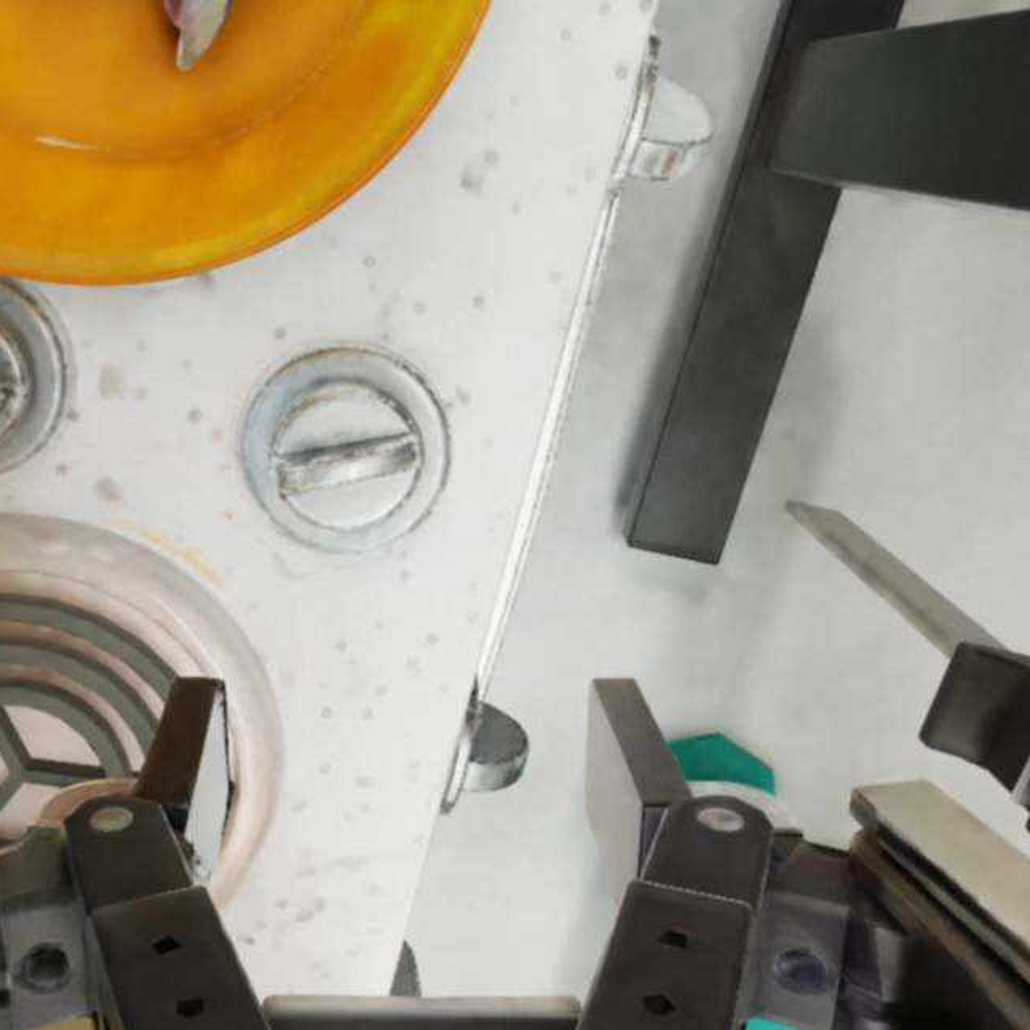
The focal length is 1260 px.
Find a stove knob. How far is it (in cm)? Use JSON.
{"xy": [331, 463], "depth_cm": 29.6}
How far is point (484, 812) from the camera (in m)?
1.002
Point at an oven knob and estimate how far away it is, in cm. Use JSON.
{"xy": [494, 756], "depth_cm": 38.5}
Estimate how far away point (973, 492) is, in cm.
91.4
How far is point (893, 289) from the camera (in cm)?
86.4
